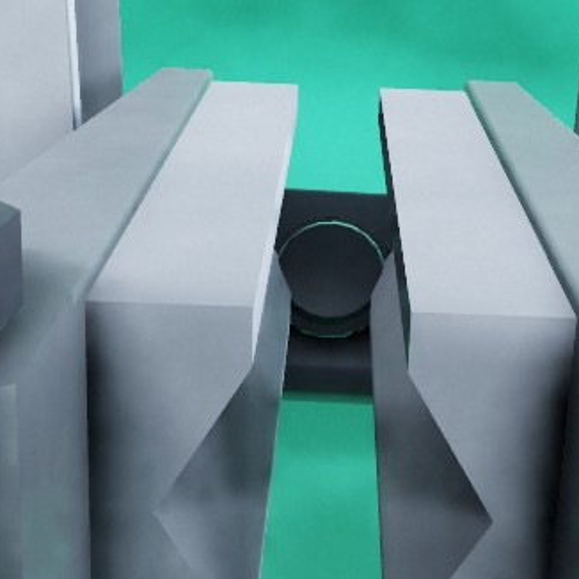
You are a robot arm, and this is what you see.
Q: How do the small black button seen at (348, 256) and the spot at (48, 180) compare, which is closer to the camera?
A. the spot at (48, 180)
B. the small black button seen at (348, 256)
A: A
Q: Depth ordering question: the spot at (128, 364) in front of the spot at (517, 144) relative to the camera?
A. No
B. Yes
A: B
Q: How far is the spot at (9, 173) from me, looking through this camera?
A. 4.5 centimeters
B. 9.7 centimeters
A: B
